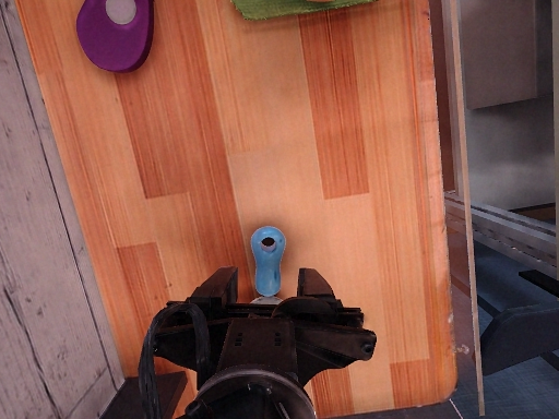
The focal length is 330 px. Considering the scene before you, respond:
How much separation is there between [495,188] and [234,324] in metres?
0.57

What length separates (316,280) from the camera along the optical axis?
17.7 centimetres

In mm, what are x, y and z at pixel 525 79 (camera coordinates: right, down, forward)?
(295, -156, 392)

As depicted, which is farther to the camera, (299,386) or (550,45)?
(550,45)

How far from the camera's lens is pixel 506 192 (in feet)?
1.82

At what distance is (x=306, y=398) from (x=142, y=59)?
0.664 feet

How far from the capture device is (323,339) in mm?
142

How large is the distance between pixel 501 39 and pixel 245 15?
39.4 centimetres

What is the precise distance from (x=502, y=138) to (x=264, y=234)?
515mm

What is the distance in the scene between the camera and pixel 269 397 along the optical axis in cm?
9.4

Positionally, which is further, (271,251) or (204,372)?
(271,251)

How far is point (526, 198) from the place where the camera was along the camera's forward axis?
55.5 centimetres

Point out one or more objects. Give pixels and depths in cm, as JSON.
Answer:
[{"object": "blue-handled grey spoon", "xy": [264, 272], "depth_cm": 21.2}]

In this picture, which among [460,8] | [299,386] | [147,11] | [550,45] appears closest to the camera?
[299,386]

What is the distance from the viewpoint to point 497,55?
433mm

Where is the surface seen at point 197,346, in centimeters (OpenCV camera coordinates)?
(-2.8, 4.7, 11.2)

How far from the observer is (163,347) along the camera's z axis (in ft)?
0.47

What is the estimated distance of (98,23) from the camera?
0.19m
